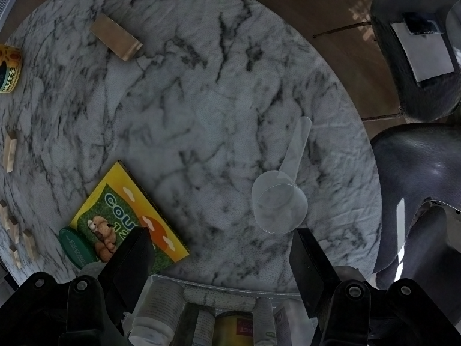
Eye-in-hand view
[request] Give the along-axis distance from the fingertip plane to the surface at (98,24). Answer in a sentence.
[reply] The surface at (98,24) lies ahead of the gripper tips, along the gripper axis, by 11.0 centimeters.
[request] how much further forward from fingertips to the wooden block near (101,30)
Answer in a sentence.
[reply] The remaining forward travel before the fingers are even with the wooden block near (101,30) is 10.9 centimeters.
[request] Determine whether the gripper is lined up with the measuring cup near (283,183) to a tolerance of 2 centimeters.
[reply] No.
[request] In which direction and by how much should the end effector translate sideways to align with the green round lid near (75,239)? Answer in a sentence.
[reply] The left-right offset of the green round lid near (75,239) with respect to the end effector is 22.9 centimeters left.
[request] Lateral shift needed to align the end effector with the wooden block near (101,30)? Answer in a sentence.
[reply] Measured sideways from the fingers, the position of the wooden block near (101,30) is 13.8 centimeters left.
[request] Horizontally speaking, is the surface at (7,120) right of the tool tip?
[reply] No.
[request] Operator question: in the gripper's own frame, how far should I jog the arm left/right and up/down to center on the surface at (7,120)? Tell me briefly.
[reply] You'd move 40.7 centimeters left and 9.3 centimeters up.
